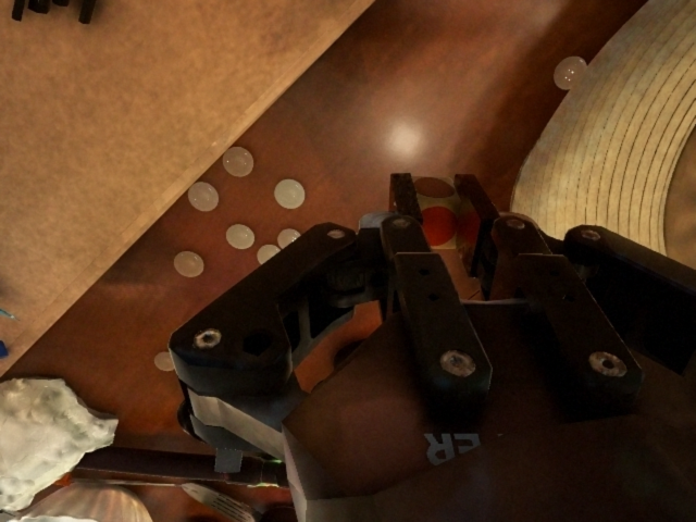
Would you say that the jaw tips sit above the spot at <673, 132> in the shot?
No.
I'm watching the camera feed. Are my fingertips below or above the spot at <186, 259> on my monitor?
The fingertips appear above the spot at <186, 259> in the camera image.
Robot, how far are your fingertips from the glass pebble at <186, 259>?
The gap is 215mm.
